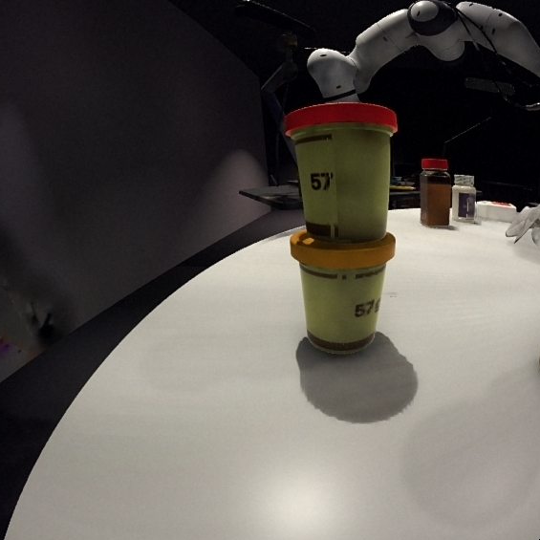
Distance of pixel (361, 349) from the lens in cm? 12.5 centimetres
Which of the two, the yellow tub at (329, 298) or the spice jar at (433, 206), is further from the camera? the spice jar
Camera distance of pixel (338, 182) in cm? 9.6 centimetres
